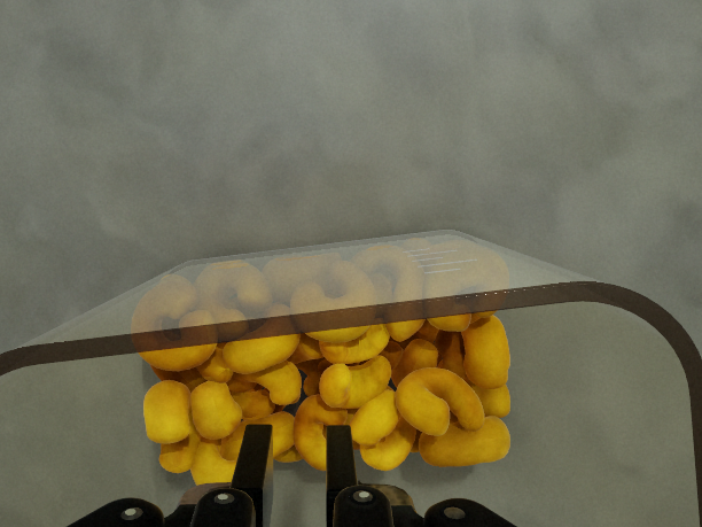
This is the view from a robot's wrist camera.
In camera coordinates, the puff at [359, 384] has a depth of 250 millimeters.
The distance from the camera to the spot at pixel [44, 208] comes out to 269 millimeters.
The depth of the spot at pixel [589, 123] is 271 millimeters.
